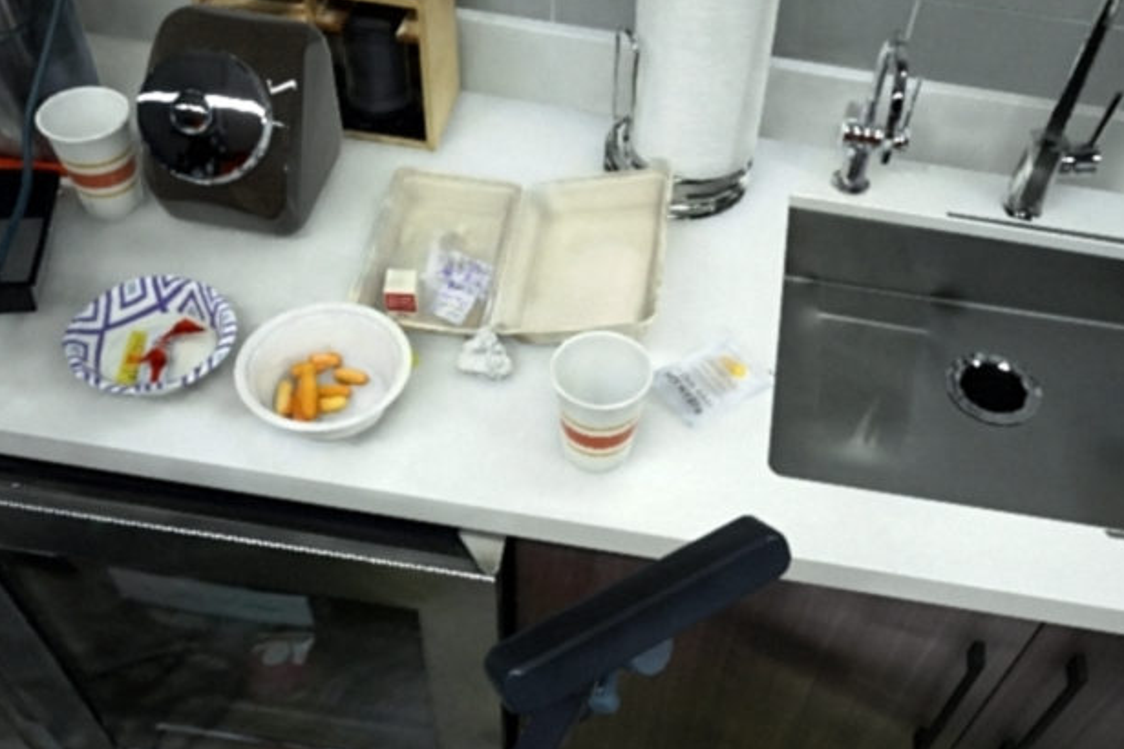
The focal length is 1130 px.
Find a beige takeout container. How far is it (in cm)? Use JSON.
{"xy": [574, 238], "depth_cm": 123.5}
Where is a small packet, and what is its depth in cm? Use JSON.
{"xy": [719, 366], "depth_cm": 114.2}
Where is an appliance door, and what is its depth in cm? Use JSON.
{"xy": [260, 598], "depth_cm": 112.9}
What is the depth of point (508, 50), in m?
1.347
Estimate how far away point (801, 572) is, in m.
1.029
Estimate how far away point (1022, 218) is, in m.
1.334
